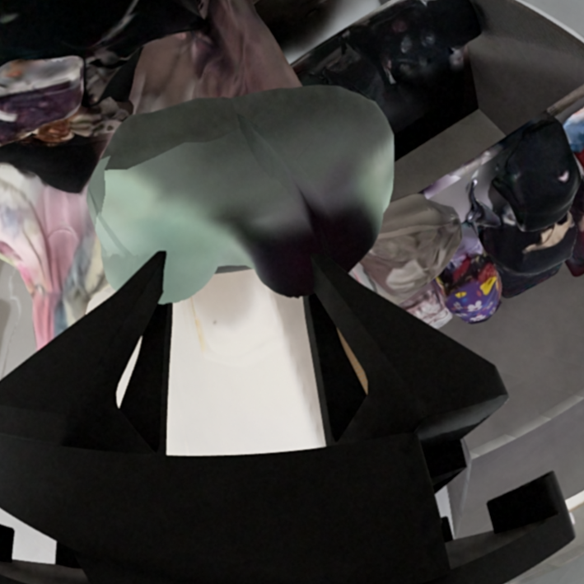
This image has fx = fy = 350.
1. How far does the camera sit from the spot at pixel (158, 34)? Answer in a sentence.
In camera coordinates, the spot at pixel (158, 34) has a depth of 31.4 centimetres.
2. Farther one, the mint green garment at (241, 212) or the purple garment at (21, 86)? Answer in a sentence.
In this photo, of the mint green garment at (241, 212) and the purple garment at (21, 86), the more distant one is the purple garment.
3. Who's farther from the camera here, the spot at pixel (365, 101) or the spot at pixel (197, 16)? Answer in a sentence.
Ranking the spot at pixel (365, 101) and the spot at pixel (197, 16) by depth, the farther comes out as the spot at pixel (197, 16).
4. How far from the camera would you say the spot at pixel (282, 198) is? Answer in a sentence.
Relative to the camera, the spot at pixel (282, 198) sits at a depth of 9.9 centimetres.
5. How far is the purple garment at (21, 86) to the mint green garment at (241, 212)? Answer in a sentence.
As the crow flies, the purple garment at (21, 86) to the mint green garment at (241, 212) is 36.6 centimetres.
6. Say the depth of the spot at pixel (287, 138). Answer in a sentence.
Measured from the camera, the spot at pixel (287, 138) is 8.7 centimetres away.
